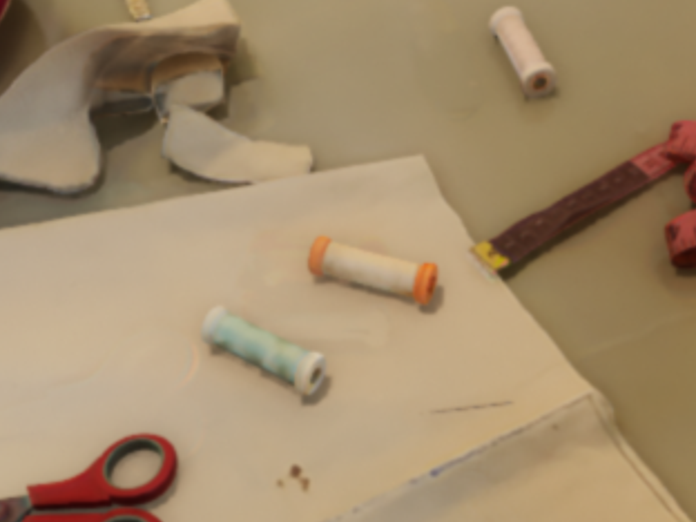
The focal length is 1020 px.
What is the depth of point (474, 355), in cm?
44.5
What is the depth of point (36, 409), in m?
0.452
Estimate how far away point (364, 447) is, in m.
0.423
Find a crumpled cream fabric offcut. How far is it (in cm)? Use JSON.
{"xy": [14, 134], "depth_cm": 54.5}
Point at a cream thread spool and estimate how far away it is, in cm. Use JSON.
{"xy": [358, 268], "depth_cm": 46.5}
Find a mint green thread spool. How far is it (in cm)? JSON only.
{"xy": [275, 355], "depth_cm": 43.6}
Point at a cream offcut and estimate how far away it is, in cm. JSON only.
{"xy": [199, 137], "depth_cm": 53.8}
